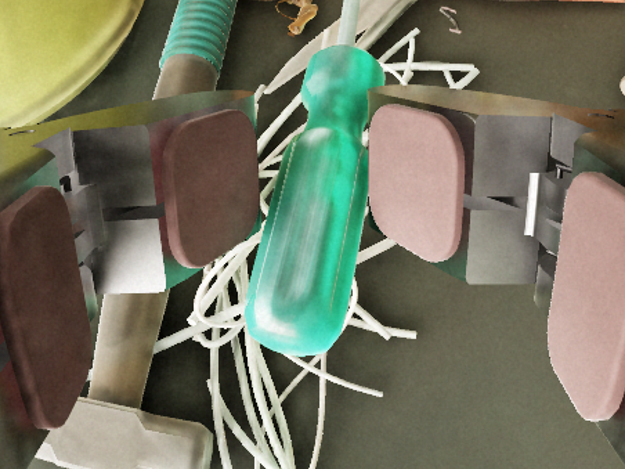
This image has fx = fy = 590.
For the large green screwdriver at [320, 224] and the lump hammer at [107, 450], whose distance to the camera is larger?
The lump hammer
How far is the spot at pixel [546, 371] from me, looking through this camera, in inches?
9.9 in
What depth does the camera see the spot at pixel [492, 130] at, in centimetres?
10.2 cm
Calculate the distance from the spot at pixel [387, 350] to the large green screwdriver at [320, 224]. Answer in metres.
0.137 m
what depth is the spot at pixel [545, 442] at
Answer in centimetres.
23.7 cm
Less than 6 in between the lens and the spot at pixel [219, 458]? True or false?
False
